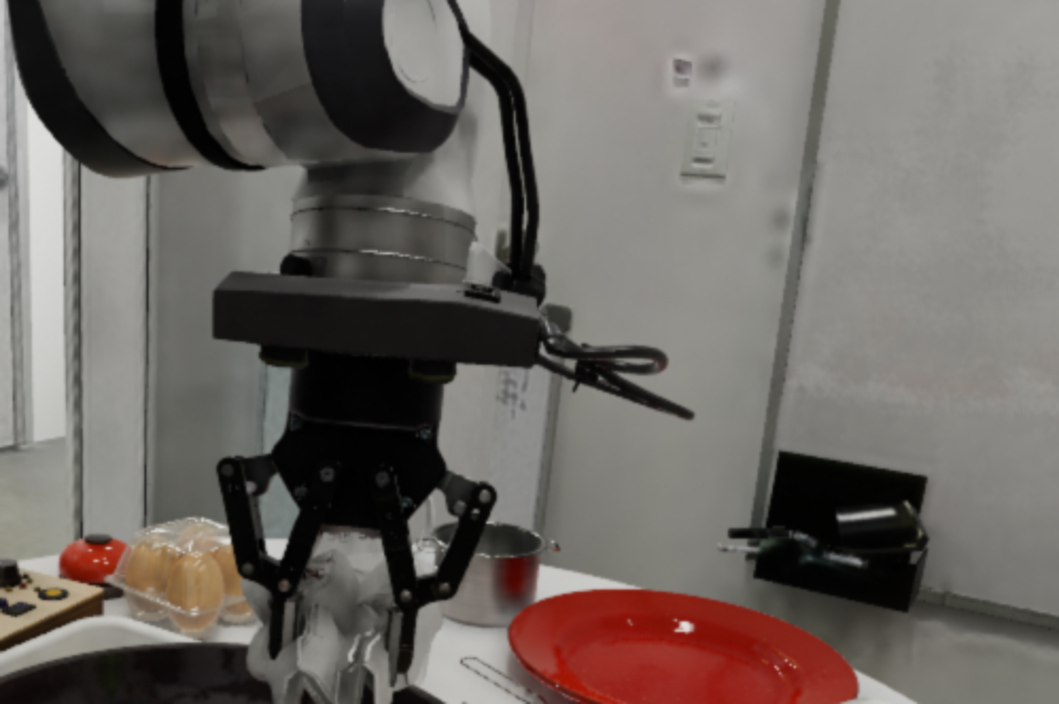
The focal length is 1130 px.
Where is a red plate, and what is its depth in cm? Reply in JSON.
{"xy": [641, 681], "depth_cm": 84.2}
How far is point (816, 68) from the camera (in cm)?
153.9
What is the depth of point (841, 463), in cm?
162.2
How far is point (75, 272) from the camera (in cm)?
224.7
